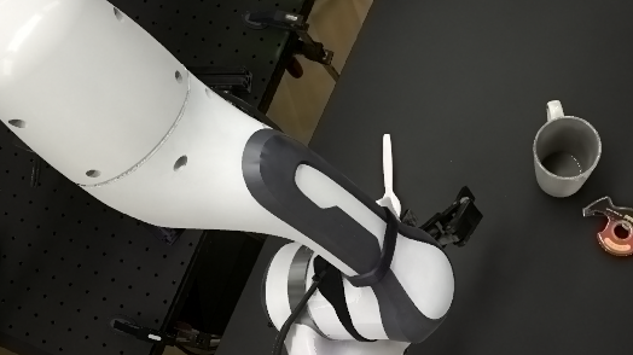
- In the real world, how wide is the white mug at pixel 556,144? Measure in centimetres. Leave out the unit.
= 8.3
